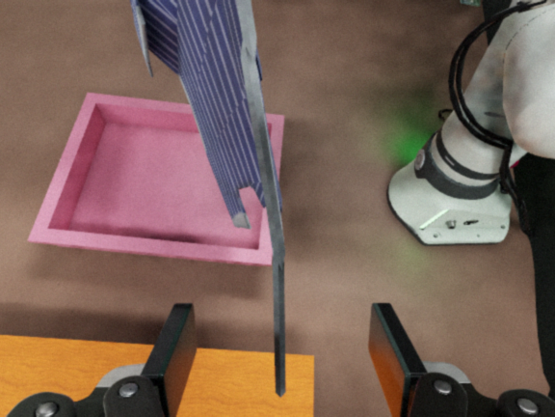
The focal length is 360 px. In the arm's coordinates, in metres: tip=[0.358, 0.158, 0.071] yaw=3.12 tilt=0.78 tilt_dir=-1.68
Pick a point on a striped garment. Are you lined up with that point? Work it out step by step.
Striped garment: pixel (181, 33)
Going straight down, the gripper lands at: (277, 324)
Gap right in the image ≈ -0.095 m
Gap up in the image ≈ 0.310 m
Image right, in the arm's axes = (cos(yaw), sin(yaw)) = (cos(3.12), sin(3.12)) = (-1.000, 0.022)
Image up, in the arm's axes = (-sin(yaw), cos(yaw)) = (-0.022, -1.000)
Move = gap right × image right + gap up × image up = -0.095 × (-1.000, 0.022) + 0.310 × (-0.022, -1.000) = (0.088, -0.312) m
Goal = tip + move = (0.358, 0.158) + (0.088, -0.312) = (0.446, -0.154) m
Length of the move = √(0.088² + (-0.312)²) = 0.324 m
Lined up (within 0.02 m)? 0.324 ≥ 0.02, so no
